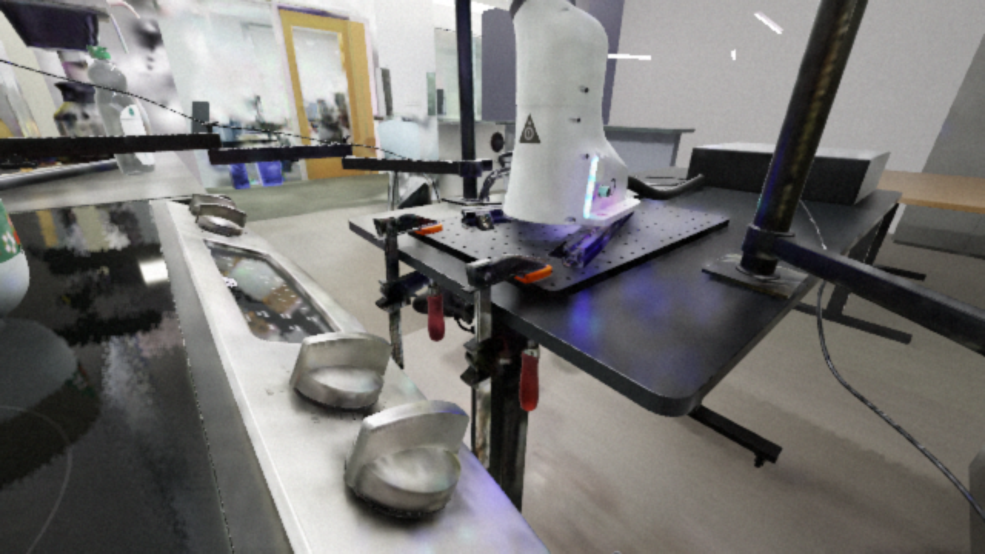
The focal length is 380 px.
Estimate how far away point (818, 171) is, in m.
0.819
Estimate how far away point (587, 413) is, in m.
1.475
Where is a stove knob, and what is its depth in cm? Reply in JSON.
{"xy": [320, 368], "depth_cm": 21.2}
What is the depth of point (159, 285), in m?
0.316
